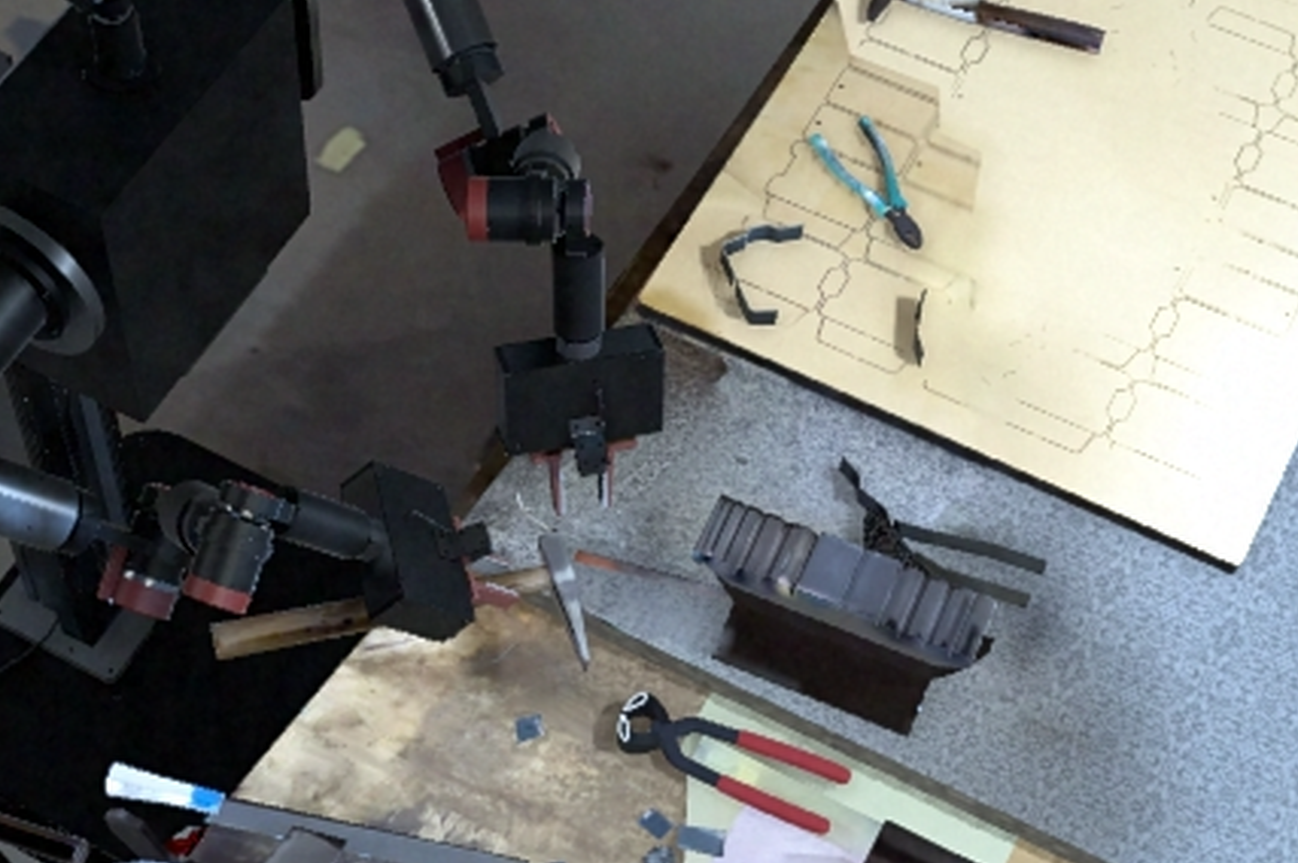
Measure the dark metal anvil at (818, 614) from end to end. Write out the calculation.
Real size ≈ 22.8 cm
Opposite edges: (714, 573), (958, 671)
Apparent size = √((958 - 714)² + (671 - 573)²) = 263 px
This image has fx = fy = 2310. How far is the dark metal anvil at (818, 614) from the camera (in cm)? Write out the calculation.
Depth = focal length · real size / apparent size = 2310 · 22.8 / 263 = 200.3 cm
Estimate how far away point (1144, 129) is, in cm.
237.8
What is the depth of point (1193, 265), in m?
2.286
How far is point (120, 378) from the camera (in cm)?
208.6
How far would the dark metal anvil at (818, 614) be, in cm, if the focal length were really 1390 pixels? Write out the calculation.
Depth = focal length · real size / apparent size = 1390 · 22.8 / 263 = 120.5 cm
